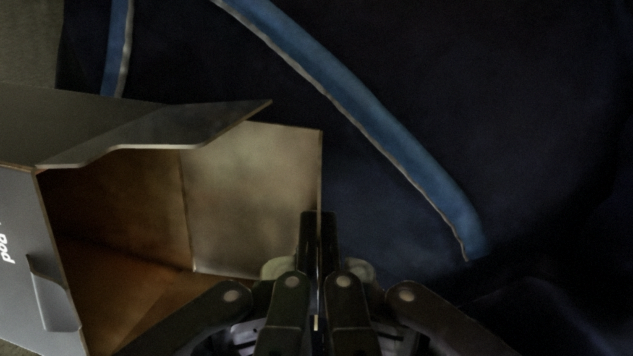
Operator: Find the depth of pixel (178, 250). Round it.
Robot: About 22 cm.
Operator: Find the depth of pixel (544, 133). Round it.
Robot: About 21 cm.
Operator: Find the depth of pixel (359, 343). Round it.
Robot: About 11 cm.
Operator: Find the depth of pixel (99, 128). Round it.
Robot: About 16 cm.
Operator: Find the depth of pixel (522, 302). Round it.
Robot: About 21 cm.
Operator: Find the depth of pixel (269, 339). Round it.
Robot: About 11 cm.
